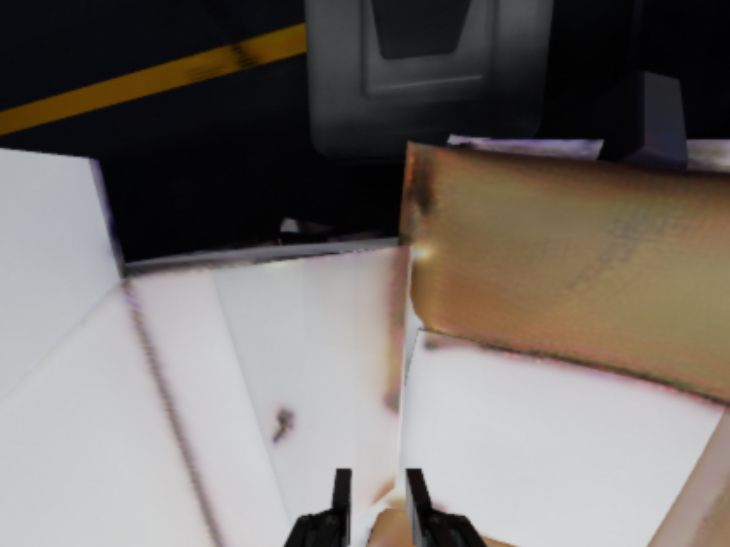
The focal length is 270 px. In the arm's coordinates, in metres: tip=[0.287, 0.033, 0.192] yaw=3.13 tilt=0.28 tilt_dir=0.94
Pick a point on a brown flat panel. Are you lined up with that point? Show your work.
Brown flat panel: pixel (589, 229)
Spot straight below the gripper: (390, 371)
Gap right in the picture ≈ 0.128 m
Gap up in the picture ≈ 0.122 m
Picture right, in the arm's axes = (cos(yaw), sin(yaw)) = (cos(3.13), sin(3.13)) = (-1.000, 0.012)
Picture up, in the arm's axes = (-sin(yaw), cos(yaw)) = (-0.012, -1.000)
Move = gap right * picture right + gap up * picture up = 0.128 * (-1.000, 0.012) + 0.122 * (-0.012, -1.000) = (-0.129, -0.120) m
New position = tip + move = (0.287, 0.033) + (-0.129, -0.120) = (0.158, -0.087) m
Distance to move = sqrt((-0.129)^2 + (-0.120)^2) = 0.176 m
Lined up (within 0.02 m)? 0.176 >= 0.02, so no
